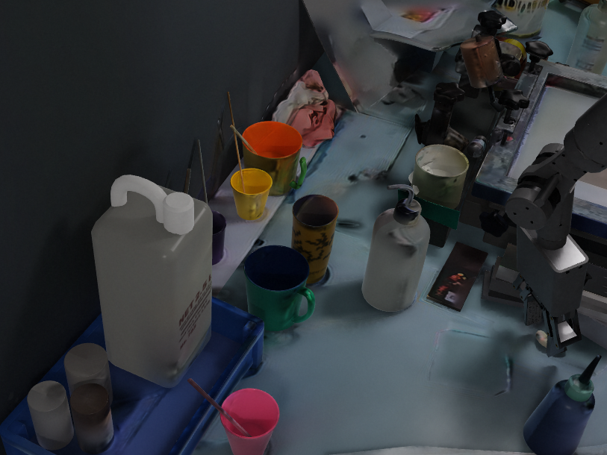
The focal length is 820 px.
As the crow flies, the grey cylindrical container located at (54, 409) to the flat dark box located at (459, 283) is 0.62 meters.
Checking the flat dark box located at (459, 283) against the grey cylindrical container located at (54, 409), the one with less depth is the grey cylindrical container.
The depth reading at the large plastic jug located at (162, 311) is 0.94 meters.
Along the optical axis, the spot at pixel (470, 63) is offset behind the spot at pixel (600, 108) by 0.58 meters.
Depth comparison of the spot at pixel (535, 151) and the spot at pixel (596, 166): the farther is the spot at pixel (535, 151).
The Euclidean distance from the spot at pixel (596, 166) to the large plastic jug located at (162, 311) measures 0.49 meters.
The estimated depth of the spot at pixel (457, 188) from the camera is 1.26 meters.
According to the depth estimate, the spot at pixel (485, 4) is 1.66 meters from the camera.
